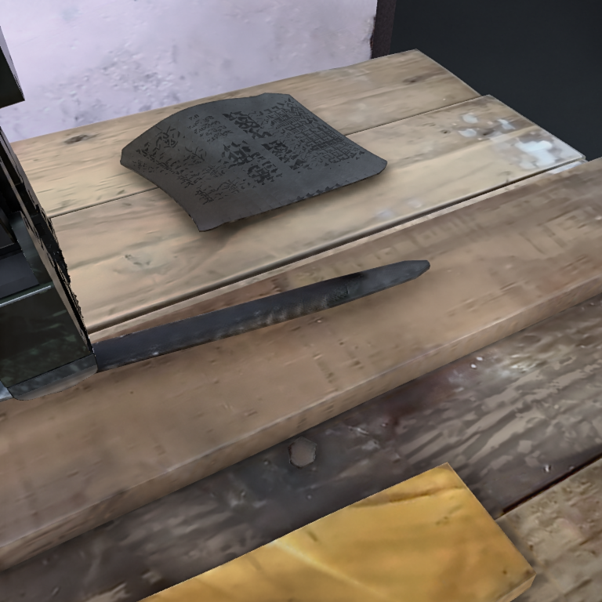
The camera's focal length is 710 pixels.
How far does the camera sit from the grey sandpaper sheet at [246, 166]? Roughly is fine.
Answer:
46 cm
Range to pixel [23, 586]? Roughly is fine.
Answer:
26 cm
Can you tell how far pixel [581, 145] is from the camera? Roughly is fine.
Answer:
191 cm
From this vantage point, how far off is the dark steel file at [145, 346]? Roughly is fine.
Answer:
28 cm
How far is it from the grey sandpaper sheet at [246, 166] over to the dark steel file at [145, 346]? Roughly is fine.
Answer:
21 cm
between pixel [566, 343] and pixel [522, 171] which is further from camera
Answer:
pixel [522, 171]
Estimate the camera's range to pixel [563, 506]. Roughly is fine.
Answer:
29 cm
Nearer to camera: pixel [469, 131], or pixel [22, 381]?
Answer:
pixel [22, 381]
